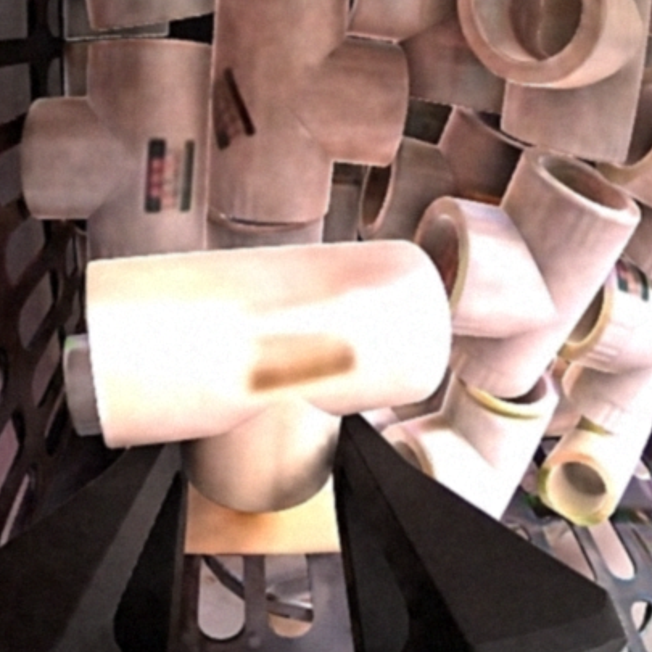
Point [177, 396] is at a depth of 8 cm.
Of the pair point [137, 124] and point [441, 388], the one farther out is point [441, 388].
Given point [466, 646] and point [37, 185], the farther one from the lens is point [37, 185].
